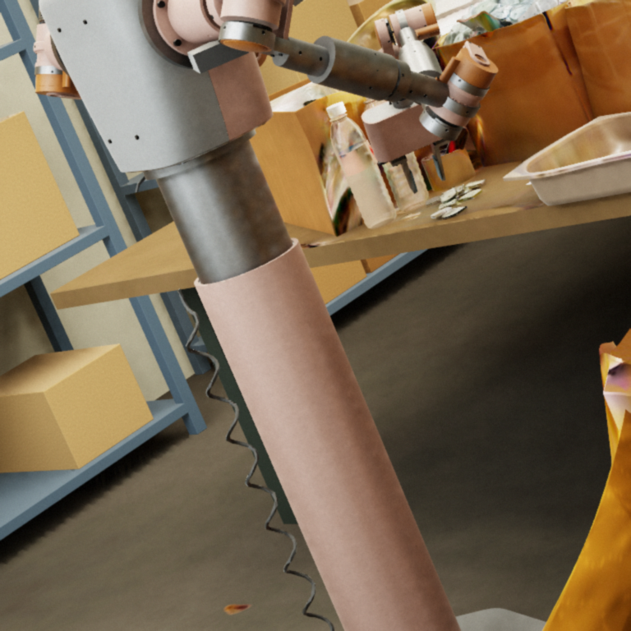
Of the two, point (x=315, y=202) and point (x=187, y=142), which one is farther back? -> point (x=315, y=202)
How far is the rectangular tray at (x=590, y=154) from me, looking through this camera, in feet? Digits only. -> 9.8
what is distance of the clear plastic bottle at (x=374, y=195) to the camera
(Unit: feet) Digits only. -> 10.5
